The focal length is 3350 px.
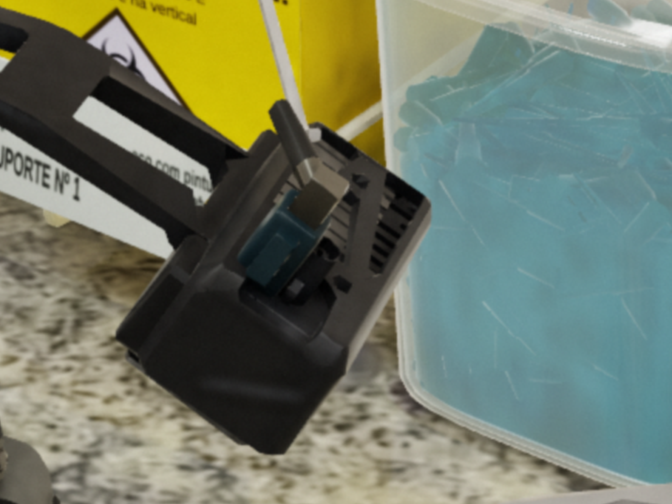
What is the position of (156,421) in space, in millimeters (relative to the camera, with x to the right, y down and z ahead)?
(-47, 44, 870)

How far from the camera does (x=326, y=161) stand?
0.649 meters

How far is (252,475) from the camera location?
84.8cm

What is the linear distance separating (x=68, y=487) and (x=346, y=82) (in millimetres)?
126

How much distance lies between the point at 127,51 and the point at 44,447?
0.106 m

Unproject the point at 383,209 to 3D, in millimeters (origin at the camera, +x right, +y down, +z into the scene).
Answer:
(9, -8, 650)

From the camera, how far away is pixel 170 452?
33.73 inches

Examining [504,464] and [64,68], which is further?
[504,464]

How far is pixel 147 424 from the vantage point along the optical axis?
0.868 metres

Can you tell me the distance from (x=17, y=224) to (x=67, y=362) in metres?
0.078

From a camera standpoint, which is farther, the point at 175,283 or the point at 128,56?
the point at 128,56

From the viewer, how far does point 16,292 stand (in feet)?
3.040

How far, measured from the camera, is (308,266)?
1.986 feet

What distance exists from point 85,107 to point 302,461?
11.0 centimetres

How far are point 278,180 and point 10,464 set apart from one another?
0.112m

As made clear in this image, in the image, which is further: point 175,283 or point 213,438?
point 213,438

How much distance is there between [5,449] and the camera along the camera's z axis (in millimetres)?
711

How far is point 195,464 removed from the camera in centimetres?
85.2

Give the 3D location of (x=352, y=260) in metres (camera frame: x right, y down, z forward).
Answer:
(0.003, 0.002, 0.625)

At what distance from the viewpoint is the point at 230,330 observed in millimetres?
606

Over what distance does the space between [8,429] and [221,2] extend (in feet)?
0.405
